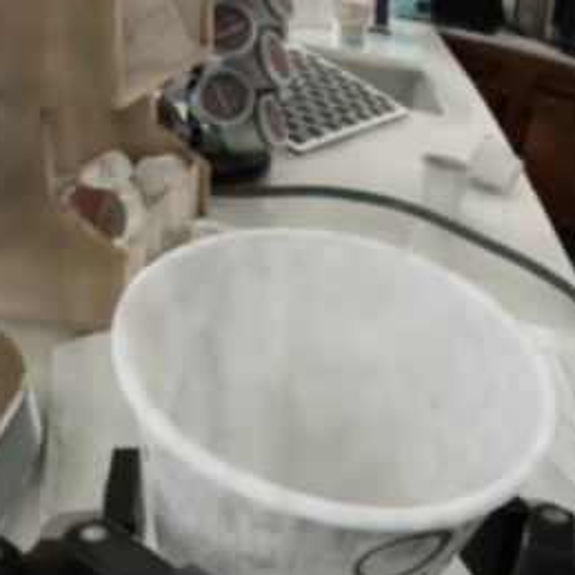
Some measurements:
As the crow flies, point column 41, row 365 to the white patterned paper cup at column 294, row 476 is 19.2 cm.
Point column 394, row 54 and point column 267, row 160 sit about 98.8 cm from each other.
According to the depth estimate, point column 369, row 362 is 17.1 cm from the camera.
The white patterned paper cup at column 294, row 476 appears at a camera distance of 19.1 cm.
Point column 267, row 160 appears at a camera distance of 59.9 cm.
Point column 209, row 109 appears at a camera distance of 51.7 cm.
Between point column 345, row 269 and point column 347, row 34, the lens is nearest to point column 345, row 269.
